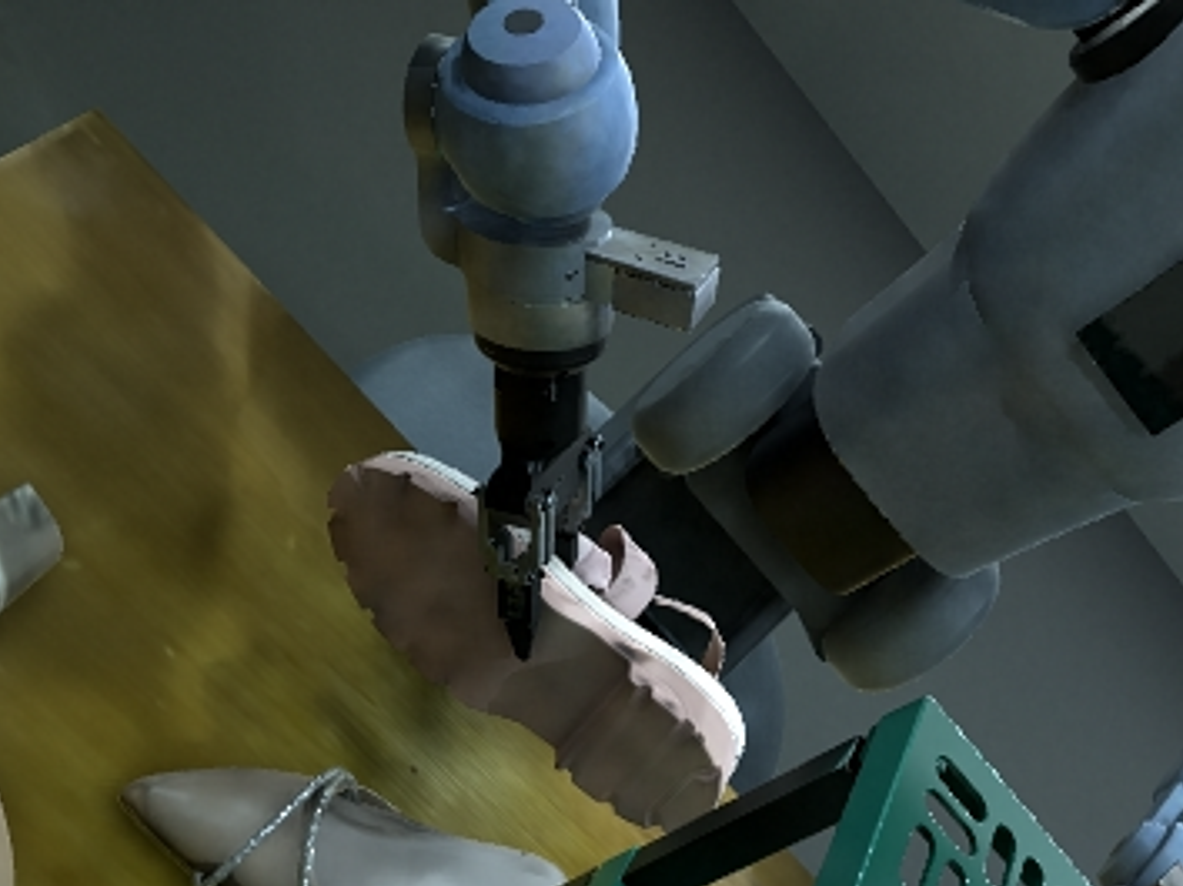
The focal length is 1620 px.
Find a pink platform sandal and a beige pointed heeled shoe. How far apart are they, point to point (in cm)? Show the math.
Pink platform sandal: pixel (596, 720), depth ≈ 93.7 cm
Beige pointed heeled shoe: pixel (305, 850), depth ≈ 92.0 cm
Gap across the image ≈ 17.9 cm
Depth gap = 93.7 - 92.0 = 1.7 cm
Distance = sqrt(gap across the image^2 + depth gap^2) = sqrt(17.9^2 + 1.7^2) = 18.0 cm
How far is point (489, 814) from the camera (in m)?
1.094
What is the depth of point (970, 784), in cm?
67.5
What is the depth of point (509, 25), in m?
0.732
